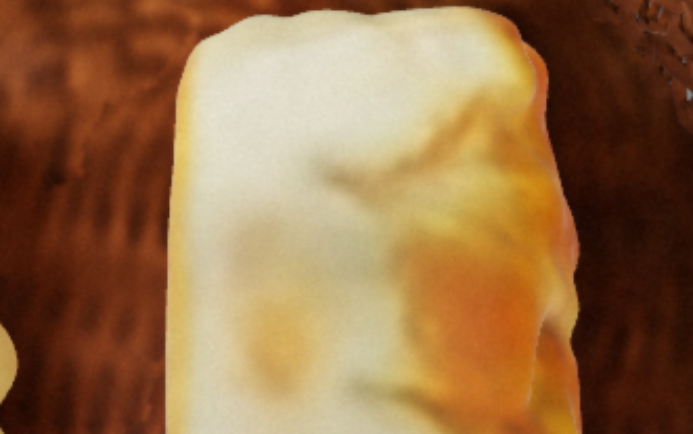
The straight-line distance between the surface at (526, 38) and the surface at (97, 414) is 84 millimetres.
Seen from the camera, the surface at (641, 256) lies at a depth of 235 millimetres.
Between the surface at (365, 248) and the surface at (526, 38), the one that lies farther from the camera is the surface at (526, 38).
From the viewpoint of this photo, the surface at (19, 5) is 244 millimetres away.
